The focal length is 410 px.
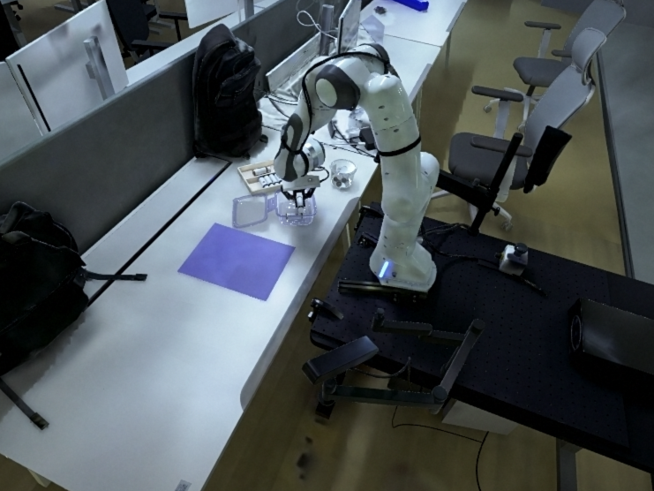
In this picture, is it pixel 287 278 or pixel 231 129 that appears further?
pixel 231 129

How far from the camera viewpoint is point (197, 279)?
4.455 feet

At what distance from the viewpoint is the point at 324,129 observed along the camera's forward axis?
2.077m

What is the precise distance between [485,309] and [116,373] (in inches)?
44.09

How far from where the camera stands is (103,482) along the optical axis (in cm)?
93.4

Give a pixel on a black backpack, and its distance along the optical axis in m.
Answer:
(226, 110), 1.723 m

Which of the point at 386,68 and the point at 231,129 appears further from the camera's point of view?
the point at 231,129

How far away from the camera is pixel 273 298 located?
132.7 centimetres

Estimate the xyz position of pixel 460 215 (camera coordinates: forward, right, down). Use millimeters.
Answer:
(2805, 917, -204)

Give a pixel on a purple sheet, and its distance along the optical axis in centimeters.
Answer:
(222, 249), 145.6 centimeters

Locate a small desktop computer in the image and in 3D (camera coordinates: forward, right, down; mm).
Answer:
(628, 358), at (1144, 850, 316)

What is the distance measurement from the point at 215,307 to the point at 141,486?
50.7 centimetres

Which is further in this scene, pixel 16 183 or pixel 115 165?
pixel 115 165

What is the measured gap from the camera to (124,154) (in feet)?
4.771

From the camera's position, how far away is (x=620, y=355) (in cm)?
114.8

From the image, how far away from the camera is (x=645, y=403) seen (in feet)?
3.790

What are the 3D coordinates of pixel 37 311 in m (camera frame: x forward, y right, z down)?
(1.077, -0.765, 0.173)

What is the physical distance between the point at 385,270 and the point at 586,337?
60.9 centimetres

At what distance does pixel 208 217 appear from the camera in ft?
5.141

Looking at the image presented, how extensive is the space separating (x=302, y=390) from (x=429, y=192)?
117.9cm
